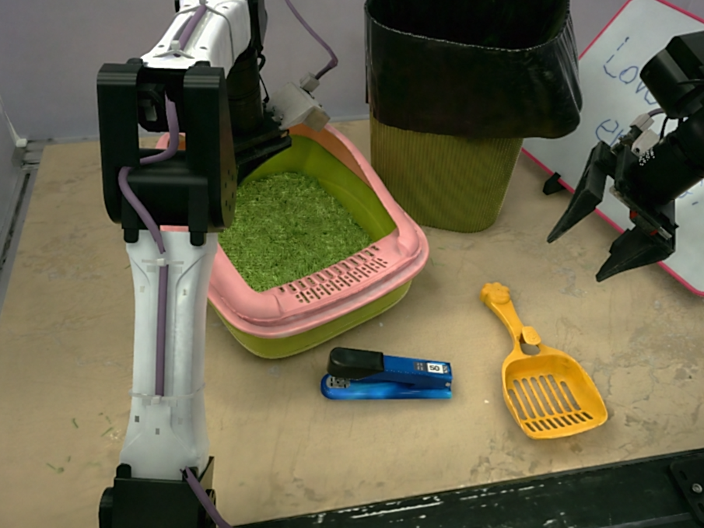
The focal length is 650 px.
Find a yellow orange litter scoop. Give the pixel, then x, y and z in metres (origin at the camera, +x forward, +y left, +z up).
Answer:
(579, 389), at (0.759, -0.267, -0.148)

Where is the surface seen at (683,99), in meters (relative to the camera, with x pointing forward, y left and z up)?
(0.623, -0.320, 0.159)

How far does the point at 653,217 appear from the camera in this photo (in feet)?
2.135

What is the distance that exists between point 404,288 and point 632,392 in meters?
0.300

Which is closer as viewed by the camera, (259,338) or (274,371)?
(259,338)

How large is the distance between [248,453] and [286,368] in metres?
0.118

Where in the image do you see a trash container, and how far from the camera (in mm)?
(510, 51), 726 mm

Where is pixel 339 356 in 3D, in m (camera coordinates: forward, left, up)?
(0.719, 0.014, -0.103)

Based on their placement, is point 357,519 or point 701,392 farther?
point 701,392

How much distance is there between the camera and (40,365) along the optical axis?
775 millimetres

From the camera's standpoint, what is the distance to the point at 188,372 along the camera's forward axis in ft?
1.661

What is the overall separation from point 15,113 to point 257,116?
0.561m

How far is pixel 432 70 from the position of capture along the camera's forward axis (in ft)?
2.508

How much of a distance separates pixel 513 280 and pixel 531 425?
0.781ft

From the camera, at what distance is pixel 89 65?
1054 mm

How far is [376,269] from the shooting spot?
30.34 inches

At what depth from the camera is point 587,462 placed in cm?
70.3

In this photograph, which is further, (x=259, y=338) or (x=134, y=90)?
(x=259, y=338)

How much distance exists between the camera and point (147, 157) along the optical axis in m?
0.487
